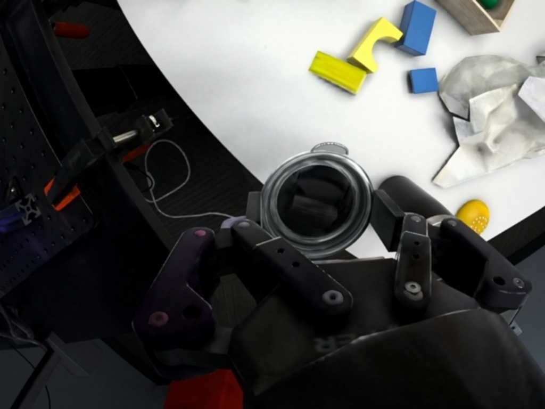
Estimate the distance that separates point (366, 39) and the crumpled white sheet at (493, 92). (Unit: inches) 6.1 inches
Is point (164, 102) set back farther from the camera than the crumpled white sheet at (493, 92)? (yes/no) yes
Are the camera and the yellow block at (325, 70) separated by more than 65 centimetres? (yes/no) no
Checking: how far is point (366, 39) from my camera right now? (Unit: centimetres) 24.7 centimetres
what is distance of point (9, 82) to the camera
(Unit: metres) 0.162 metres
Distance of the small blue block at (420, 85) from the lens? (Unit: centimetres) 27.2 centimetres
